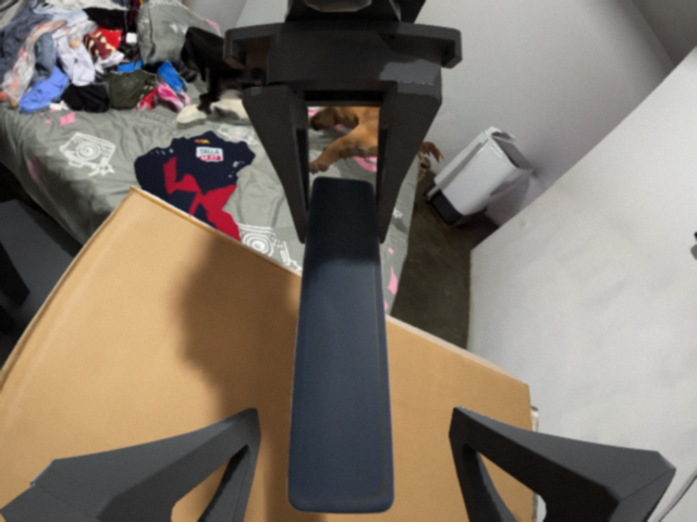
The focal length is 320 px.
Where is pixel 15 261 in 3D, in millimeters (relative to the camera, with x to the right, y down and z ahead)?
(-947, 2, 540)

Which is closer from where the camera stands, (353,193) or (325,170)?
(353,193)

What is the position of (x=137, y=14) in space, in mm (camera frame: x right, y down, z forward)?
(-780, -913, 726)

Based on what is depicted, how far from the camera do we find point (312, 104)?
16.4 centimetres

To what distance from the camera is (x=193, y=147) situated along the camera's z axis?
0.786 m

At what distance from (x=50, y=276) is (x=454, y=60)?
39.57 inches

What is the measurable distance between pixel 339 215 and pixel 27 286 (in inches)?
37.61

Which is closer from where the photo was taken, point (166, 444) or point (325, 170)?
point (166, 444)

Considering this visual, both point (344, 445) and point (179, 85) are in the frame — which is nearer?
point (344, 445)

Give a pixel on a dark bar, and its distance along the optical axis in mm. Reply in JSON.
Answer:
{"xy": [337, 343], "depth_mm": 118}

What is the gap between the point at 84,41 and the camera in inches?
23.76

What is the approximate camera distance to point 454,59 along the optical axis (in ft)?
0.356

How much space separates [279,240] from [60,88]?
2.914 ft

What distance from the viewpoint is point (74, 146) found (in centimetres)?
58.0

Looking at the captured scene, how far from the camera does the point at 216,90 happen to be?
3.068 feet

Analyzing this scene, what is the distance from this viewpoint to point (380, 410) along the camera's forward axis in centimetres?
10.2

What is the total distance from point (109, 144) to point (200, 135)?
282mm

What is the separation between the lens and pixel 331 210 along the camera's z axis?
0.525 feet
